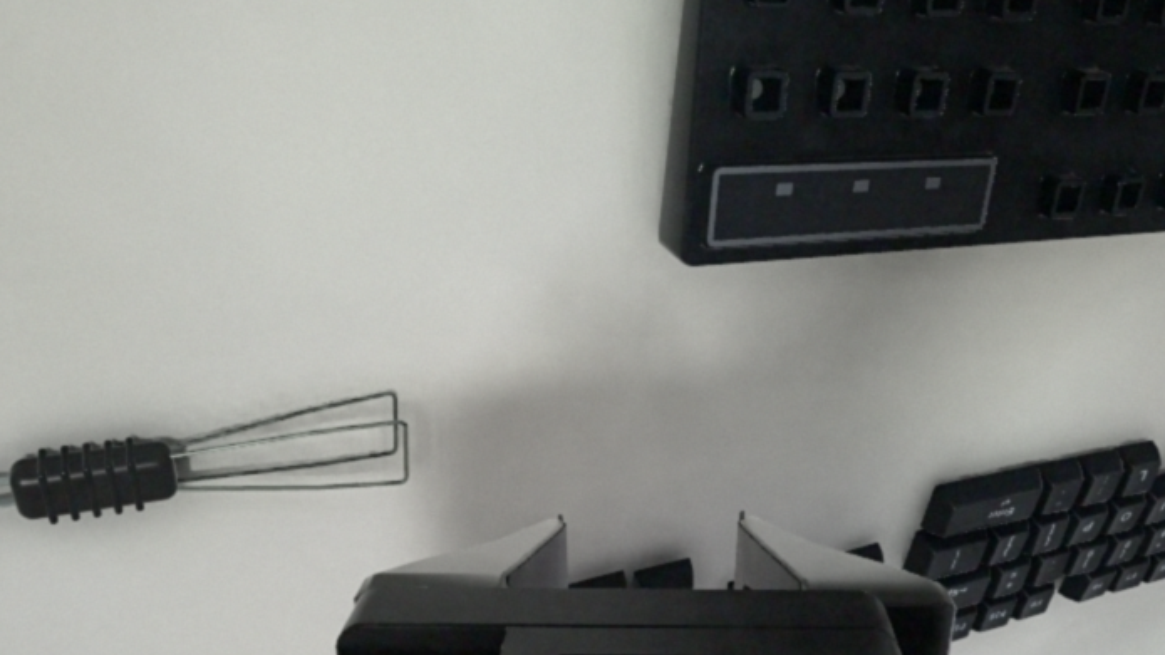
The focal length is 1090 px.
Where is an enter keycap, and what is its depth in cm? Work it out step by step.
Location: (969, 513)
Edges: (923, 515), (1042, 488)
Size in pixels = √((1042 - 923)² + (515 - 488)²) = 122 px
Actual size ≈ 4.1 cm
Distance from the camera = focal length × actual size / size in pixels = 1090 × 4.1 / 122 = 36.6 cm
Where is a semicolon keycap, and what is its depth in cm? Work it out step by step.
Location: (1095, 471)
Edges: (1098, 452), (1098, 502)
Size in pixels = 502 - 452 = 50 px
Actual size ≈ 1.8 cm
Distance from the camera = focal length × actual size / size in pixels = 1090 × 1.8 / 50 = 39.2 cm
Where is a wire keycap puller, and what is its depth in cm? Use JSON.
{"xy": [103, 489], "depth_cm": 21.9}
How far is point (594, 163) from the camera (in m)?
0.23
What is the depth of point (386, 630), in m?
0.13
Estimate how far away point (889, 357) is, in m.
0.31
